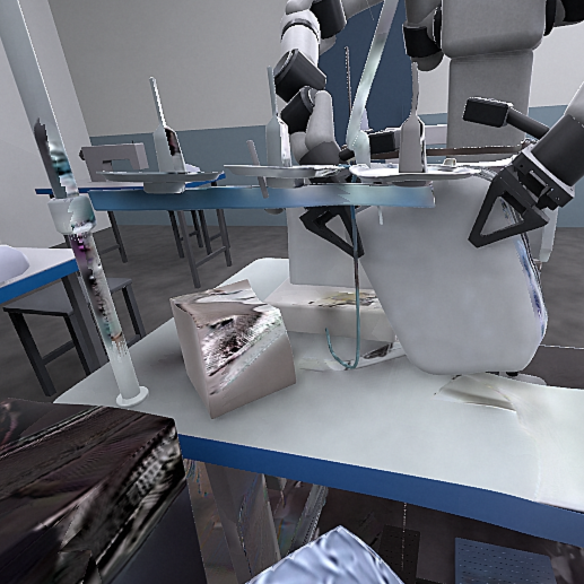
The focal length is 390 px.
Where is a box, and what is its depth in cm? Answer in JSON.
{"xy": [214, 342], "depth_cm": 44.4}
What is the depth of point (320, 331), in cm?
64.7
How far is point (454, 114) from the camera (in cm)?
87.7
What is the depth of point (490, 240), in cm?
41.6
